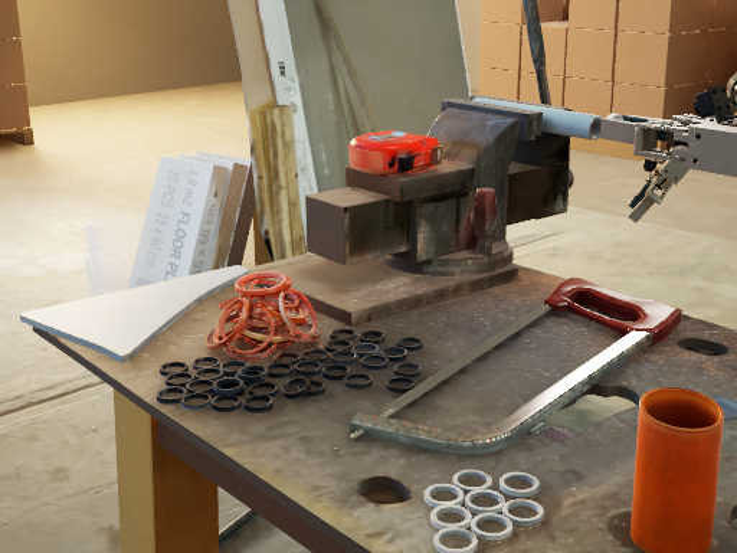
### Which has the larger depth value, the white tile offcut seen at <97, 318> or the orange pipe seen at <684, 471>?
white tile offcut

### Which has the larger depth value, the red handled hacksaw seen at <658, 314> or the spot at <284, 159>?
spot at <284, 159>

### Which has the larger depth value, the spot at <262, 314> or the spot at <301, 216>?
spot at <301, 216>

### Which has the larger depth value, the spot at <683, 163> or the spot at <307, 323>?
spot at <683, 163>

